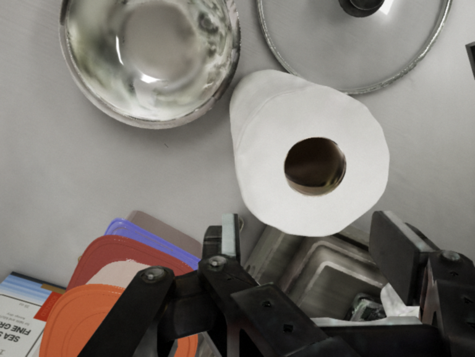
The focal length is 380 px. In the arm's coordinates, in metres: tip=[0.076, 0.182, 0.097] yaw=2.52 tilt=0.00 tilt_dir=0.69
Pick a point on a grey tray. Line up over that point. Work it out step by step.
Grey tray: at (315, 241)
Where the gripper would land: (275, 168)
Offset right in the image: about 0.082 m
Offset up in the image: about -0.159 m
Image right, in the arm's axes = (cos(yaw), sin(yaw)) = (cos(2.52), sin(2.52)) = (-0.813, 0.582)
Image up, in the arm's axes = (-sin(yaw), cos(yaw)) = (-0.582, -0.813)
Move = offset right * image right + offset up * image up = 0.082 * (-0.813, 0.582) + (-0.159) * (-0.582, -0.813) = (0.026, 0.177) m
New position = tip + move = (0.076, 0.182) + (0.026, 0.177) = (0.102, 0.359) m
Distance to move = sqrt(0.026^2 + 0.177^2) = 0.179 m
Lined up to begin with (within 0.02 m)? 0.179 >= 0.02, so no
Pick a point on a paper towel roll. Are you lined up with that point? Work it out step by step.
Paper towel roll: at (335, 155)
Where the gripper would land: (275, 168)
Offset right in the image: about 0.046 m
Offset up in the image: about 0.002 m
Image right, in the arm's axes = (cos(yaw), sin(yaw)) = (cos(2.52), sin(2.52)) = (-0.813, 0.582)
Image up, in the arm's axes = (-sin(yaw), cos(yaw)) = (-0.582, -0.813)
Move = offset right * image right + offset up * image up = 0.046 * (-0.813, 0.582) + 0.002 * (-0.582, -0.813) = (-0.039, 0.025) m
New position = tip + move = (0.076, 0.182) + (-0.039, 0.025) = (0.037, 0.207) m
Distance to move = sqrt((-0.039)^2 + 0.025^2) = 0.046 m
Lined up (within 0.02 m)? 0.046 >= 0.02, so no
